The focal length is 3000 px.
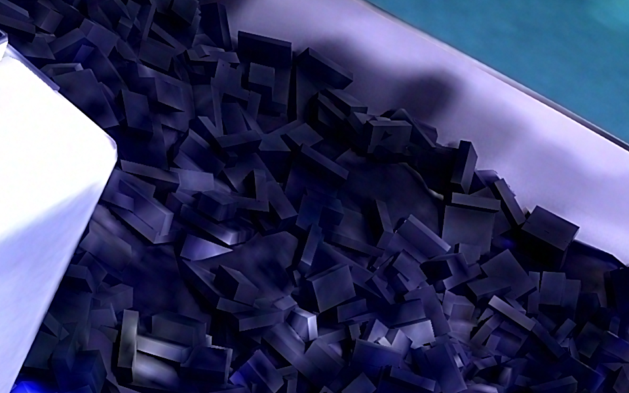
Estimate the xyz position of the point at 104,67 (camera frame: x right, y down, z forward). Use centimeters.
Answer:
(-3.8, -2.3, 53.8)

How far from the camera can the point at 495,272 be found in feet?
1.813

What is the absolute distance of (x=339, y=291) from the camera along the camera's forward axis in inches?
20.61

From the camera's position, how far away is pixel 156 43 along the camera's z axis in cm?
56.1

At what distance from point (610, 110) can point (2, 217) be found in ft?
1.154

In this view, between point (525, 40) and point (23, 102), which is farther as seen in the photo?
point (525, 40)

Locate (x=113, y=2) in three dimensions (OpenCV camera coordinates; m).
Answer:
(-0.037, -0.036, 0.550)

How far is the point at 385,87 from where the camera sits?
23.36 inches

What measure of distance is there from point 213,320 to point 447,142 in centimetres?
10.0

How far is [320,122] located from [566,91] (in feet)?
0.487

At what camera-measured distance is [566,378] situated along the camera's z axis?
0.535 meters

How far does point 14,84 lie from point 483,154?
21.2 cm

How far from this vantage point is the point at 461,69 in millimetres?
584

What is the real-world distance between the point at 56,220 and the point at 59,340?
9.3 centimetres

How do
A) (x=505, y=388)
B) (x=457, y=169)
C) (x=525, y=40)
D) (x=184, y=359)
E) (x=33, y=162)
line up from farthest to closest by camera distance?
1. (x=525, y=40)
2. (x=457, y=169)
3. (x=505, y=388)
4. (x=184, y=359)
5. (x=33, y=162)

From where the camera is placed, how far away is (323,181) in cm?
55.0

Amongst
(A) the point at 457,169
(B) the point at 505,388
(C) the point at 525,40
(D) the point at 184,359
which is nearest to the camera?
(D) the point at 184,359

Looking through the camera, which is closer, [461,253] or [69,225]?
[69,225]

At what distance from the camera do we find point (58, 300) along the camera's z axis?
0.488 m

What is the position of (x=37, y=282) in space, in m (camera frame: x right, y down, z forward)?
(-0.037, 0.011, 0.399)

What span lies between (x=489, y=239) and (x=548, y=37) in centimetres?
15.8

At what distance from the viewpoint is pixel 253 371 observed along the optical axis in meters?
0.493

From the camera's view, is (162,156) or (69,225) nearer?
(69,225)
